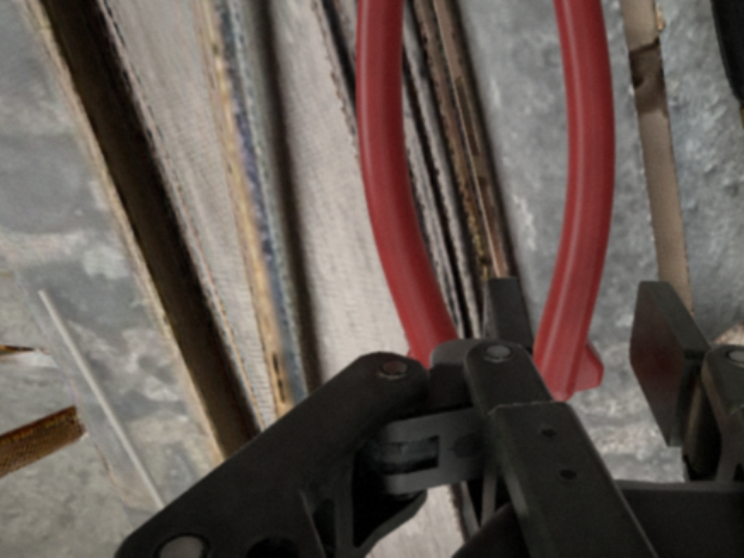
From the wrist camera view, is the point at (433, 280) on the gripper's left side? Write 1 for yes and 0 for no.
1

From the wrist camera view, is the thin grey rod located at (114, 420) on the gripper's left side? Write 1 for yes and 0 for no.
1

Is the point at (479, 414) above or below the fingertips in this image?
below

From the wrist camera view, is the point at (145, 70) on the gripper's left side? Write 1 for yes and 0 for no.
1

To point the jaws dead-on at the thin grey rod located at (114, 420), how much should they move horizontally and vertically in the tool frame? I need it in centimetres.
13.1 cm left / 5.0 cm down

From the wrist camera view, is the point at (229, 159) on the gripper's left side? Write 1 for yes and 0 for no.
1

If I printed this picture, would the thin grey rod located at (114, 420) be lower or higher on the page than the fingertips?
lower

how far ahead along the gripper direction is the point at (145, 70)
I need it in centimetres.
approx. 2.4 cm

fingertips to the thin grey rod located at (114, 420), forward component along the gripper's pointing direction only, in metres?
approx. 0.030 m

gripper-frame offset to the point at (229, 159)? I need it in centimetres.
8.5 cm left / 3.2 cm up / 2.4 cm forward

